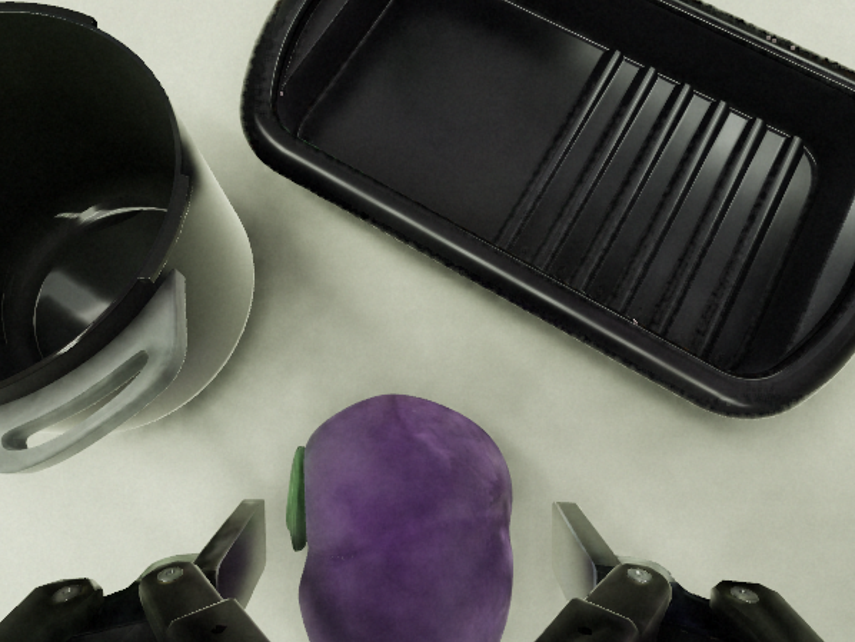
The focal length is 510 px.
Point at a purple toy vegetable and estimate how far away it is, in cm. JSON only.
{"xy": [402, 575], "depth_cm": 12.7}
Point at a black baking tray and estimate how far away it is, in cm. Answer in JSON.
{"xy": [688, 156], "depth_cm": 21.9}
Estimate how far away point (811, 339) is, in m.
0.174
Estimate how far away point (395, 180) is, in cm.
21.8
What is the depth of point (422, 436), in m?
0.145
